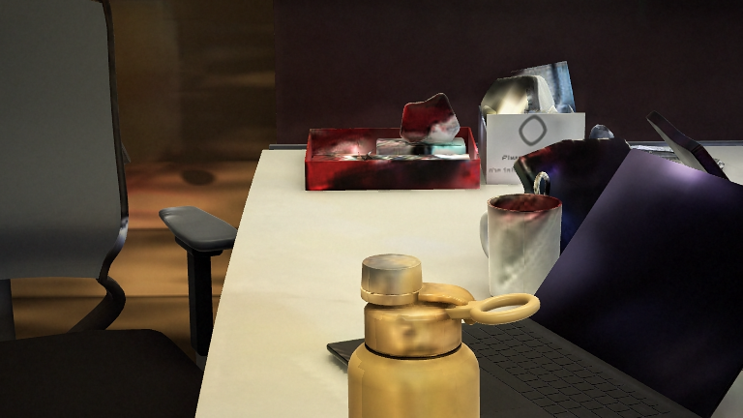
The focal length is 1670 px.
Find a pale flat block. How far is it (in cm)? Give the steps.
Position in the image: (440, 149)
Opposite edges: (376, 147), (465, 145)
Apparent span = sqrt((465 - 376)**2 + (147 - 145)**2) = 89 px
Physical span ~ 13.7 cm
Distance from the camera = focal length * physical span / apparent span = 1670 * 13.7 / 89 = 257.1 cm
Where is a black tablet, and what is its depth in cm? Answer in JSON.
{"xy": [690, 152], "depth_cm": 180.8}
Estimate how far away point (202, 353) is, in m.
2.54
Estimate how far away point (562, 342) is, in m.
1.71
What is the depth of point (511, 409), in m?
1.53
